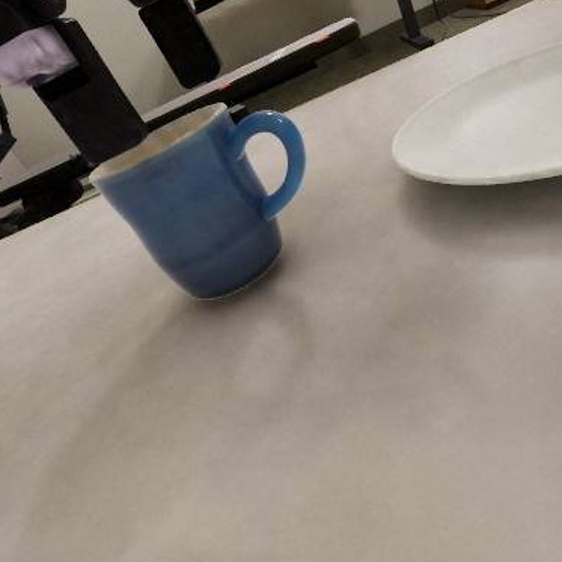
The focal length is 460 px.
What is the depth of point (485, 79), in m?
0.255
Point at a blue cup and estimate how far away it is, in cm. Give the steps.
Position in the image: (207, 196)
Endpoints: (144, 248), (298, 128)
Span in pixels = √((298 - 144)² + (248 - 128)²) = 195 px
Actual span ≈ 7.9 cm
Depth = focal length × actual span / span in pixels = 460 × 7.9 / 195 = 18.6 cm
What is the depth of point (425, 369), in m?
0.125
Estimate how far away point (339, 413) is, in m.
0.125
